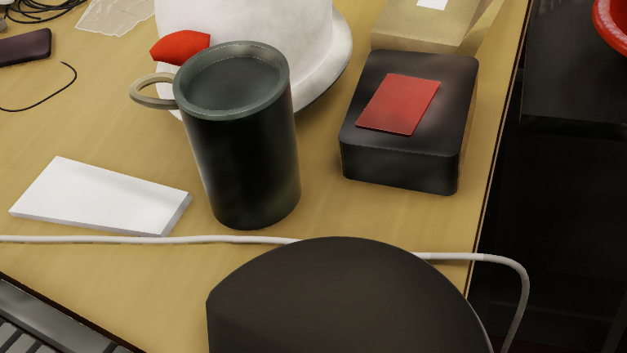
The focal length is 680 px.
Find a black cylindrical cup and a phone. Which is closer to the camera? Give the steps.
Black cylindrical cup: pixel (224, 140), depth: about 46.1 cm
Phone: pixel (15, 49), depth: about 72.6 cm
Compare the depths: 46.1 < 72.6
Answer: black cylindrical cup
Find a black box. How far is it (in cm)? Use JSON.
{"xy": [444, 185], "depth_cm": 52.8}
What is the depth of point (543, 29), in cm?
72.2
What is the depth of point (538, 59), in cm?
68.8
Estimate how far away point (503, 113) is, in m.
0.635
